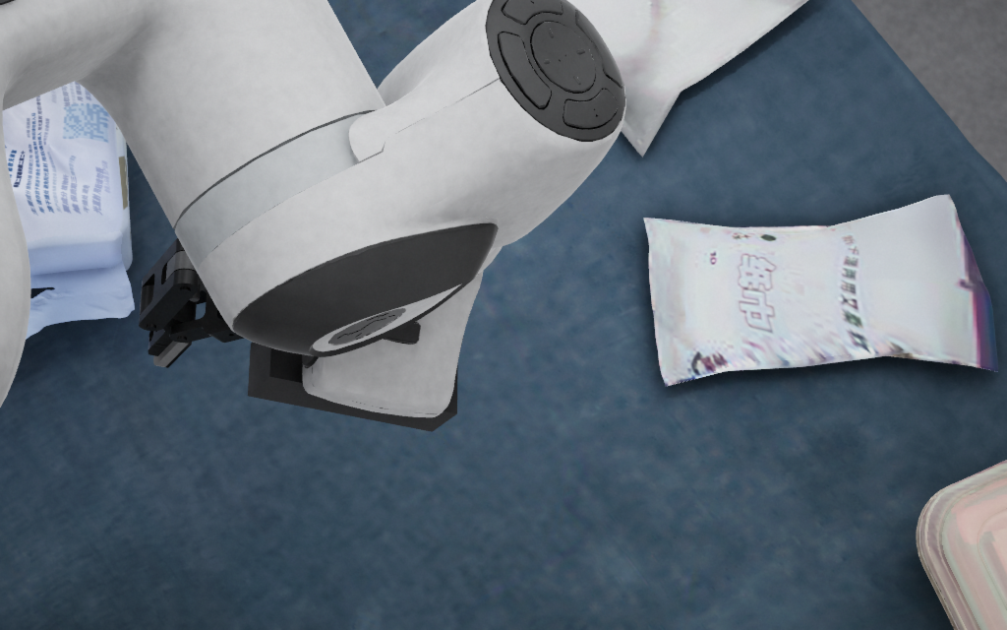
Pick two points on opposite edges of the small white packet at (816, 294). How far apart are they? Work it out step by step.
Real size ≈ 21.7 cm
Endpoints: (652, 307), (983, 282)
Size in pixels = √((983 - 652)² + (307 - 282)²) = 332 px
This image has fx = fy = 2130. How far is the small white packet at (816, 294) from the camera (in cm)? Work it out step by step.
Depth = focal length × real size / size in pixels = 2130 × 21.7 / 332 = 139.2 cm
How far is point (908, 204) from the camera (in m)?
1.41
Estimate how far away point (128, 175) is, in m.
1.34
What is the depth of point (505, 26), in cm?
81.0
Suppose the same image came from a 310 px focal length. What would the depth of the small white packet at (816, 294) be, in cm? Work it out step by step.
Depth = focal length × real size / size in pixels = 310 × 21.7 / 332 = 20.3 cm
